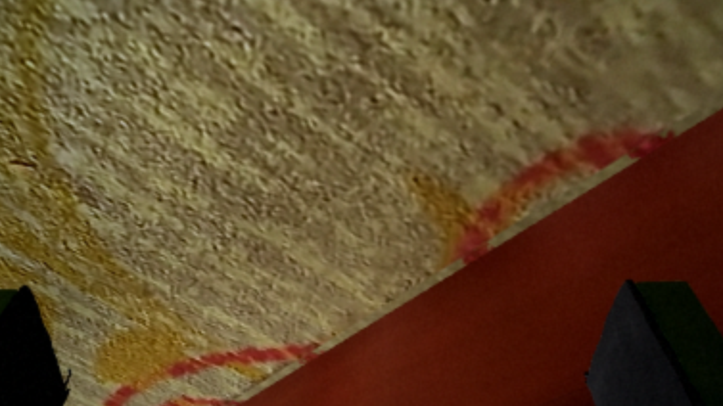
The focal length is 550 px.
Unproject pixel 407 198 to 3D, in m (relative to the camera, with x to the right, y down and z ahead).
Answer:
(0.017, -0.002, 0.212)

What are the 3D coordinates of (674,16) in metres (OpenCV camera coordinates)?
(0.089, -0.054, 0.163)

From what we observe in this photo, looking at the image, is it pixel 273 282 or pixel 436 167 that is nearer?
pixel 436 167

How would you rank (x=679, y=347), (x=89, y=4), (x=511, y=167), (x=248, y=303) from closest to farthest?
(x=679, y=347)
(x=89, y=4)
(x=511, y=167)
(x=248, y=303)

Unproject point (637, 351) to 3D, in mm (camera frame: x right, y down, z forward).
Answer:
(38, 20, 77)

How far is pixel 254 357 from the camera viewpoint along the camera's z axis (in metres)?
0.29

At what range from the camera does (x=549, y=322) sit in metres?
0.18

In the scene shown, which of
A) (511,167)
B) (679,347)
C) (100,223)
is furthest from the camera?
(100,223)

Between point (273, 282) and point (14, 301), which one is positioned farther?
point (273, 282)

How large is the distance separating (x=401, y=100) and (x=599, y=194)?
7.9 cm

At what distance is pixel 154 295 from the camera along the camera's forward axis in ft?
0.85

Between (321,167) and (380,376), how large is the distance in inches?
3.78

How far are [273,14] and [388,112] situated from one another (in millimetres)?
50

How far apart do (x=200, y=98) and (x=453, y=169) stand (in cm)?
9.4

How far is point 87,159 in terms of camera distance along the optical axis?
0.21 metres

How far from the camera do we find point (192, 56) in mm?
177

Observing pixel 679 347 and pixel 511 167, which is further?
pixel 511 167

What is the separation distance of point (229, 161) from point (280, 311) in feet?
0.29

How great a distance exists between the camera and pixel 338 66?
178mm

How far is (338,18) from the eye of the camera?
16.7 centimetres

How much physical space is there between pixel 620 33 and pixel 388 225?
104 mm

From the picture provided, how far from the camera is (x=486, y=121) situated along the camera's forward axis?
7.43 inches

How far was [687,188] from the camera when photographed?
0.573ft
